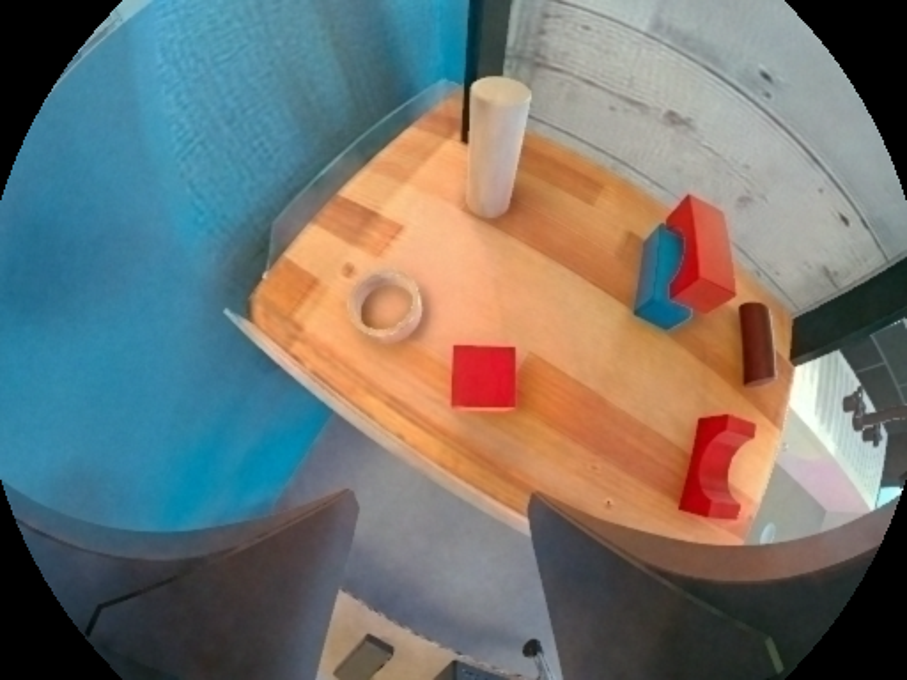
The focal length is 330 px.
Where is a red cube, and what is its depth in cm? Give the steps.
Location: (488, 388)
Edges: (482, 345), (482, 410)
Apparent size = 410 - 345 = 65 px
Real size ≈ 2.9 cm
Depth = focal length · real size / apparent size = 330 · 2.9 / 65 = 14.7 cm
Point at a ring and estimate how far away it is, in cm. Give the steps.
Location: (364, 287)
Edges: (360, 331), (412, 279)
Apparent size = √((412 - 360)² + (331 - 279)²) = 74 px
Real size ≈ 3.9 cm
Depth = focal length · real size / apparent size = 330 · 3.9 / 74 = 17.4 cm
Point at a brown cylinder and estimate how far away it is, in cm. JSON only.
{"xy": [753, 360], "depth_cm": 15.5}
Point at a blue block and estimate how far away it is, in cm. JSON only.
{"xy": [665, 259], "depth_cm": 16.3}
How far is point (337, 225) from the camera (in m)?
0.20
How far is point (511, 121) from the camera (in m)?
0.13
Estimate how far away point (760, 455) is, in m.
0.15
